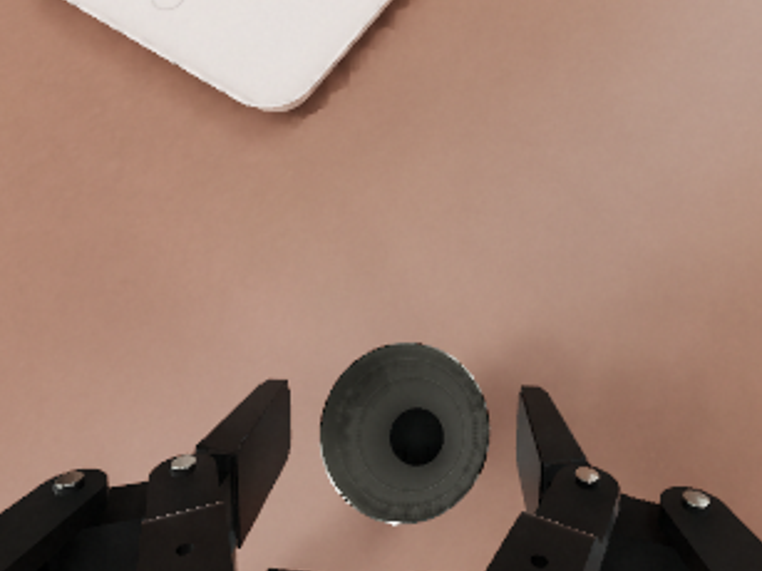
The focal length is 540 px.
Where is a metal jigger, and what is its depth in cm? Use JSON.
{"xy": [400, 453], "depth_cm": 19.1}
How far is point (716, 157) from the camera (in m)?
0.307
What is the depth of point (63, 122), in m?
0.324
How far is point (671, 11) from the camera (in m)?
0.347
